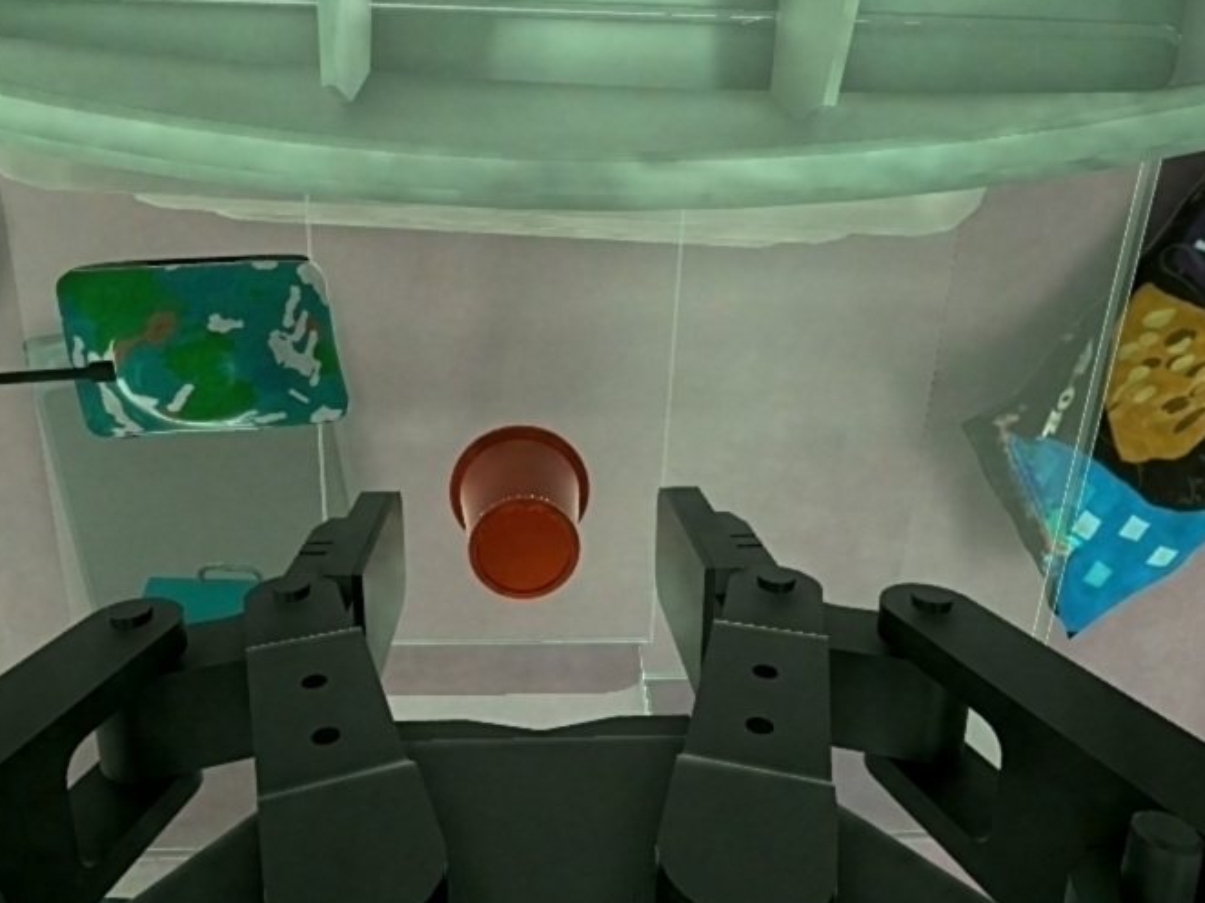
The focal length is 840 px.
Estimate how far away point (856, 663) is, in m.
0.106
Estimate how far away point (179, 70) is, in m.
0.110
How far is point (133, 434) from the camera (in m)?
0.164
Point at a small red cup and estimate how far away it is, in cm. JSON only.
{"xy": [496, 487], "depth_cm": 16.6}
